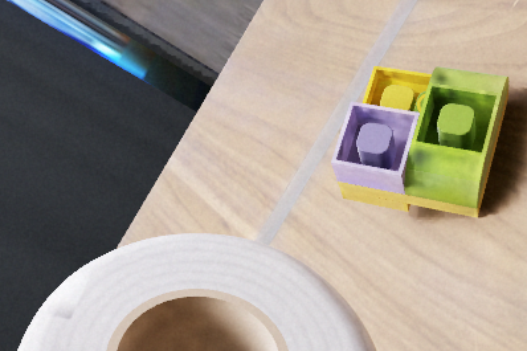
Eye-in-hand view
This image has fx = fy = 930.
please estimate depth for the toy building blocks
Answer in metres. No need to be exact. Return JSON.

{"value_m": 0.41}

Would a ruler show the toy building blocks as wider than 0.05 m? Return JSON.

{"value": true}

